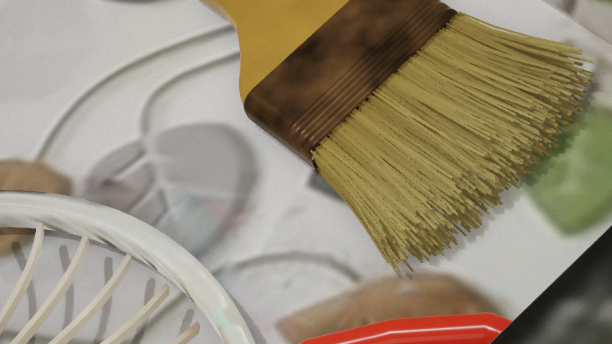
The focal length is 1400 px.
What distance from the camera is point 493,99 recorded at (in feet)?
1.233

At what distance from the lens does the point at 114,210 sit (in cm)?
38.6

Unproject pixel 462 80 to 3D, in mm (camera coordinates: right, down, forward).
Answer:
(43, -25, 382)

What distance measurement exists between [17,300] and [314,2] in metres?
0.123

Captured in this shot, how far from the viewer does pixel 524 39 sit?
0.383 m

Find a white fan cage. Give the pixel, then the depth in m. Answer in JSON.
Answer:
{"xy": [233, 325], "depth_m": 0.353}

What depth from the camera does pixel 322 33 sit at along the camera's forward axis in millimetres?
403

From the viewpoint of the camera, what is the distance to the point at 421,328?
0.349 metres

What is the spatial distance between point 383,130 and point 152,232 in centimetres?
6.9

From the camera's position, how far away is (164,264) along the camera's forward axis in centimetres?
37.2

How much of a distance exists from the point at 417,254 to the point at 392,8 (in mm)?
76

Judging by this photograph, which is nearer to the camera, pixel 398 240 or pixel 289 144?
pixel 398 240

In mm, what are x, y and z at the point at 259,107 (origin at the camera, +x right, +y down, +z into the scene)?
(-13, -18, 395)

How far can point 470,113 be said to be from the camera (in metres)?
0.374

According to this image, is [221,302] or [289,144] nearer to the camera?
[221,302]

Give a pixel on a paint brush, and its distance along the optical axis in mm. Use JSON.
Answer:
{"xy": [460, 143], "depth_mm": 366}

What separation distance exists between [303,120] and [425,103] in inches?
1.35

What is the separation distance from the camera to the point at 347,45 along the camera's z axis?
0.398 meters
